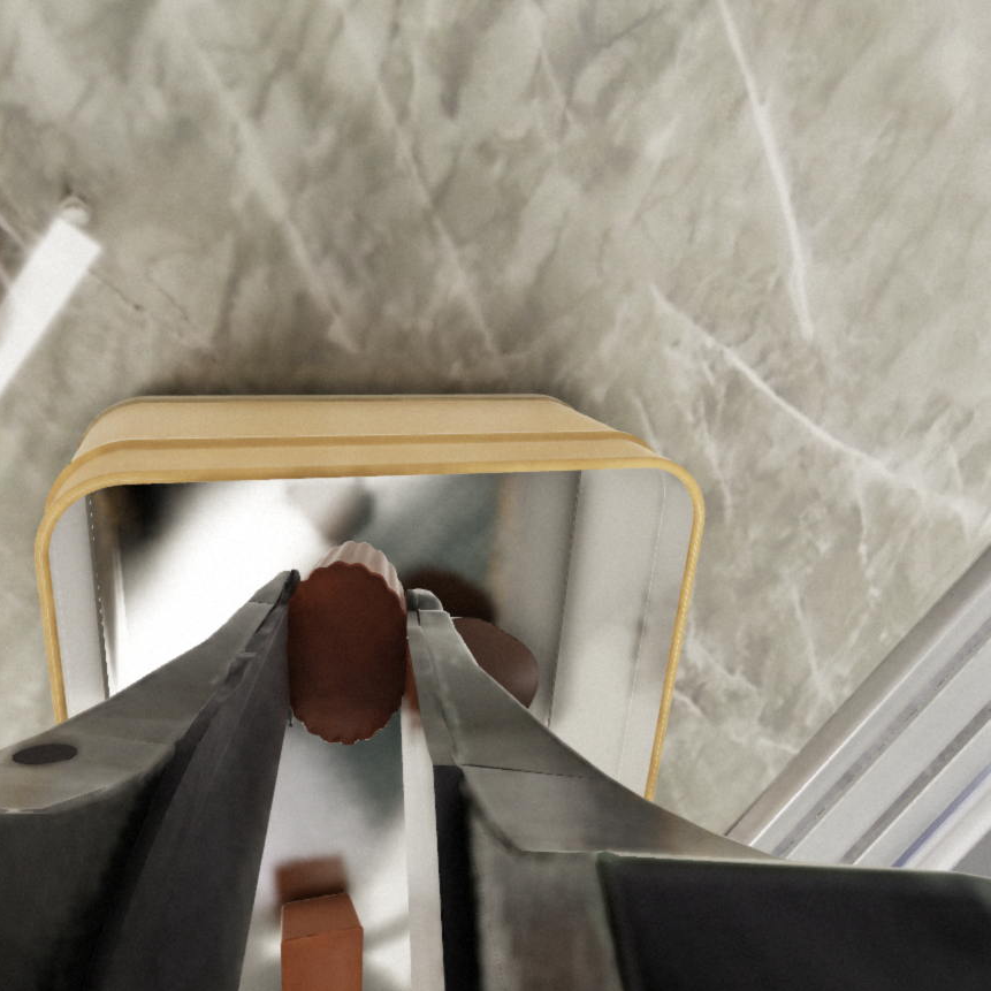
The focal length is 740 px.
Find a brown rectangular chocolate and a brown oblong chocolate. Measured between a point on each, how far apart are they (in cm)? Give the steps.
Brown rectangular chocolate: at (337, 985), depth ≈ 20.2 cm
Brown oblong chocolate: at (356, 602), depth ≈ 12.9 cm
Difference in the image plane ≈ 11.6 cm
Depth difference = 20.2 - 12.9 = 7.3 cm
Distance = √(difference in the image plane² + depth difference²) = √(11.6² + 7.3²) = 13.7 cm
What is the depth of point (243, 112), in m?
0.143
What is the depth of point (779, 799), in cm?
24.8
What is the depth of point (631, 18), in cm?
15.5
